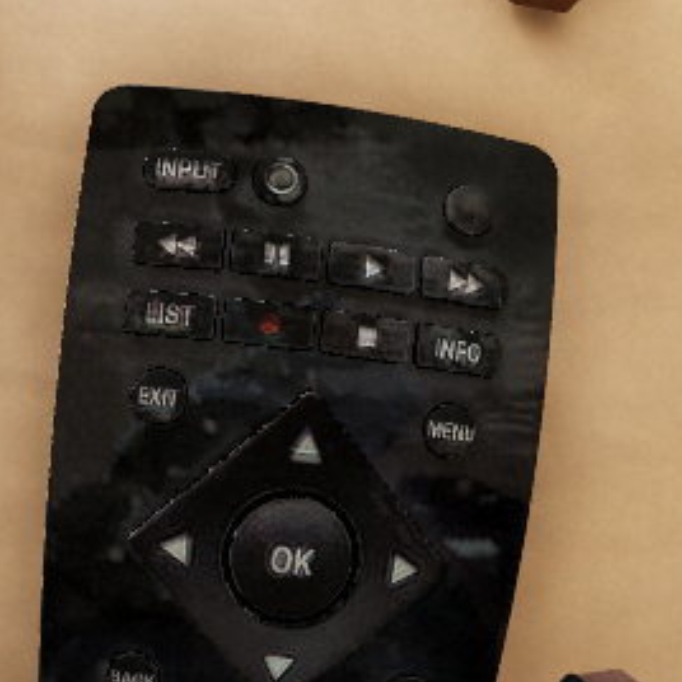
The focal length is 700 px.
(1) What distance is the surface at [589, 159] from the camera at in metres? Leave out the unit.
Solution: 0.111
(2) Give me the depth of the surface at [237, 492]. Report lengths in metres. Leave out the unit.
Solution: 0.070
(3) How long would a straight line from the surface at [24, 410] to the surface at [240, 54] be in metres? Leave out the unit.
Solution: 0.063
(4) What depth would a depth sensor at the camera report for the surface at [561, 367] in metres? Leave out the unit.
Solution: 0.107
